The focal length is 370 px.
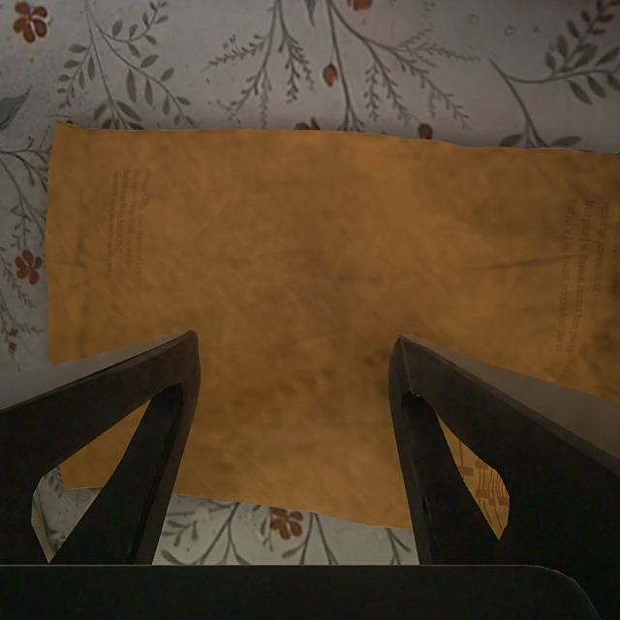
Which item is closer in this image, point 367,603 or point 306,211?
point 367,603

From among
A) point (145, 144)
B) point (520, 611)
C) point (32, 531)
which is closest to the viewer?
point (520, 611)

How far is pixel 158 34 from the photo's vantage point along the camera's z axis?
156mm

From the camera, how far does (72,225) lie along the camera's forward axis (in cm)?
16.0

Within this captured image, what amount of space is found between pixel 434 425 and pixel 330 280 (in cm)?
6.6

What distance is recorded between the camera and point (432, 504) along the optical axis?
0.074m

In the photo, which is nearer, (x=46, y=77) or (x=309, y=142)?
(x=309, y=142)

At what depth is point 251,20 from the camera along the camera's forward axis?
152 mm

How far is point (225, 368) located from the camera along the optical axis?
0.476 ft

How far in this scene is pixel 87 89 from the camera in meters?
0.161

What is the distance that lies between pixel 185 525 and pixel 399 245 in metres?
0.157

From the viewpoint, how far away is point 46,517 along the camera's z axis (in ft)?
0.588

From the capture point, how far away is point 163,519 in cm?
8.0

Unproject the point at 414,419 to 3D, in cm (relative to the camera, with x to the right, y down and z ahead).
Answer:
(2.4, 2.5, 8.6)

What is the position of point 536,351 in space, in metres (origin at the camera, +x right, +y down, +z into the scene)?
(0.079, 0.014, 0.130)

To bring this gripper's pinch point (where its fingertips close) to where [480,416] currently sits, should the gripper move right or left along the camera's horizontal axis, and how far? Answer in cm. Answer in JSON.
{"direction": "right", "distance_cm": 2.7}

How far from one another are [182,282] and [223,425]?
0.190 feet

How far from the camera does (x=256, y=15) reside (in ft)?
0.496

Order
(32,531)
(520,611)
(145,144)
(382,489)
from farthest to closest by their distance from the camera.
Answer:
(145,144)
(382,489)
(32,531)
(520,611)

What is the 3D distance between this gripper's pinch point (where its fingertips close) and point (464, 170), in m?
0.091

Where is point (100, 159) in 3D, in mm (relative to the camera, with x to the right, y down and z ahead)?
(-87, -63, 155)

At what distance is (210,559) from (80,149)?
0.624 feet

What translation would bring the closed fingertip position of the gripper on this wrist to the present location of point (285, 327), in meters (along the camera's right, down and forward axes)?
(-0.005, -0.007, 0.038)

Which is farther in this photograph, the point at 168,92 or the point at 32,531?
the point at 168,92

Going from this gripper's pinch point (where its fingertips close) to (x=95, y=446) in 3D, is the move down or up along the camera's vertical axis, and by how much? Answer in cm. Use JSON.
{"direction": "down", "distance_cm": 4.7}

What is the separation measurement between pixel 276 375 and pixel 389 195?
0.257ft

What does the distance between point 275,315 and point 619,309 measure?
0.119m
